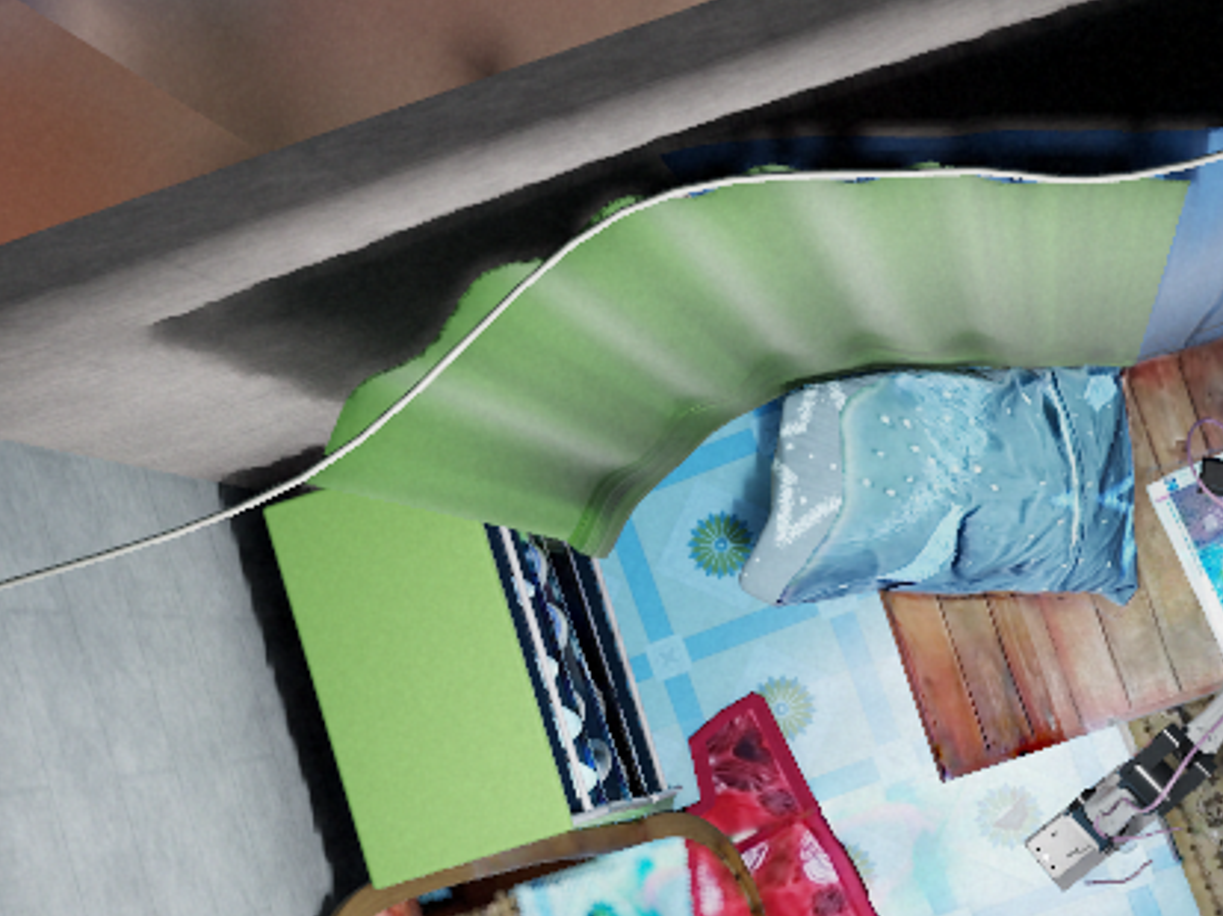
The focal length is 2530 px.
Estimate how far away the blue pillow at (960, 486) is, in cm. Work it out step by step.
Physical span ≈ 58.7 cm
Opposite edges: (771, 488), (1134, 485)
Apparent span = √((1134 − 771)² + (488 − 485)²) = 363 px
Depth = focal length × physical span / apparent span = 2530 × 58.7 / 363 = 409.1 cm
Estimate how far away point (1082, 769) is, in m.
4.375
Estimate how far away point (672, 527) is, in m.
4.487
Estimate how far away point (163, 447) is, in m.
3.283
